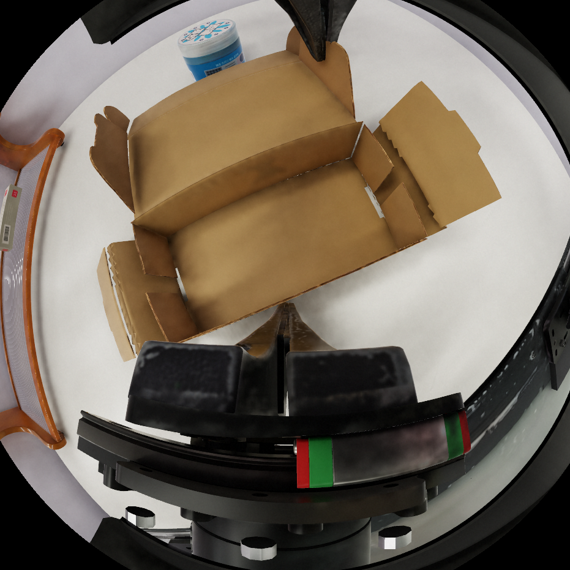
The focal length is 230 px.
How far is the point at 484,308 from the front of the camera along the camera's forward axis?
16.4cm

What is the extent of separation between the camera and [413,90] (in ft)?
0.297

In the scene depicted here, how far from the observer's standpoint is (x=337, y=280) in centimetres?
17.4

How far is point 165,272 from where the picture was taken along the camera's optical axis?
0.159 metres

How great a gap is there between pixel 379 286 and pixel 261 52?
0.318 m

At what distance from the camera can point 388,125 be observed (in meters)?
0.120

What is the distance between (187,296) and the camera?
0.587ft

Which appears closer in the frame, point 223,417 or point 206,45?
point 223,417

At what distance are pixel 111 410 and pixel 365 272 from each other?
30.4 cm

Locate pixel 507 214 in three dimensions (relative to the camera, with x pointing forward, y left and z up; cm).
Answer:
(16.4, -25.1, 7.7)

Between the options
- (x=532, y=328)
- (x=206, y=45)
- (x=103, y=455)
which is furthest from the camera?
(x=532, y=328)

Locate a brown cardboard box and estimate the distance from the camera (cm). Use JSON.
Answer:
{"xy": [240, 120], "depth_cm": 13.2}

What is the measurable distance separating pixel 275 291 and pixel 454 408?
154mm

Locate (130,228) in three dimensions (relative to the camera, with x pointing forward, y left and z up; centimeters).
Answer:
(18.8, 15.4, 5.5)

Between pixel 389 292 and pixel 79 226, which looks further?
pixel 79 226

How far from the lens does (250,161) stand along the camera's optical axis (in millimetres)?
131

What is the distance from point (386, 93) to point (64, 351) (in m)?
0.496

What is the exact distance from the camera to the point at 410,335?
0.169 m
